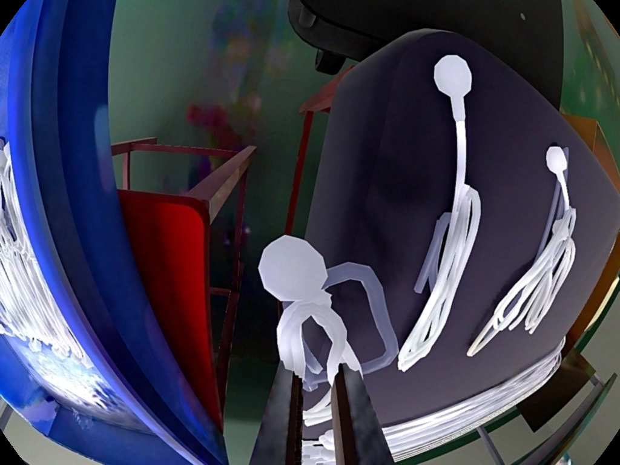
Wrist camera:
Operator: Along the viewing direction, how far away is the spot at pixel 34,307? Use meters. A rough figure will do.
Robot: approx. 0.13 meters
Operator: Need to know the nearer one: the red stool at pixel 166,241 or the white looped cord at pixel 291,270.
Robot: the white looped cord
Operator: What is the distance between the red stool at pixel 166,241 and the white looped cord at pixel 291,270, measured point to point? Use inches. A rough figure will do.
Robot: approx. 5 inches
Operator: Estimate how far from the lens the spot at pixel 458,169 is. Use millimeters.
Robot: approx. 85 millimeters
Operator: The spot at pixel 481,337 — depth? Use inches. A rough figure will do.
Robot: approx. 5 inches
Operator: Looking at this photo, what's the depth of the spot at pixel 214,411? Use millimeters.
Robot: approx. 239 millimeters
